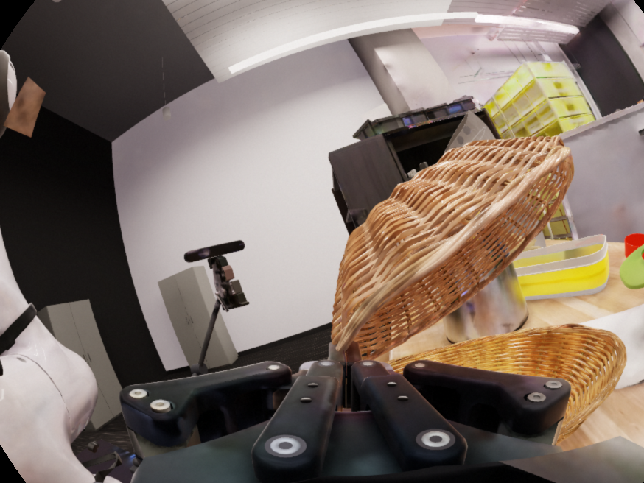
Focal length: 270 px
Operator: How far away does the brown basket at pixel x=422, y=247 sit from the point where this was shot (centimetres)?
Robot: Around 9.5 centimetres
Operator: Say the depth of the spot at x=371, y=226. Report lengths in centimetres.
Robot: Around 13.1 centimetres
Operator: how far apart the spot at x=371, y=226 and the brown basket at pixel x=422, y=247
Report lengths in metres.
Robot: Around 0.039 metres
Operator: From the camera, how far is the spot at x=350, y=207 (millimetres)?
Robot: Around 1663 millimetres
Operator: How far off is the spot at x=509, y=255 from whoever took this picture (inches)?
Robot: Around 8.2 inches
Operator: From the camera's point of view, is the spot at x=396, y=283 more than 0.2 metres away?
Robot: No
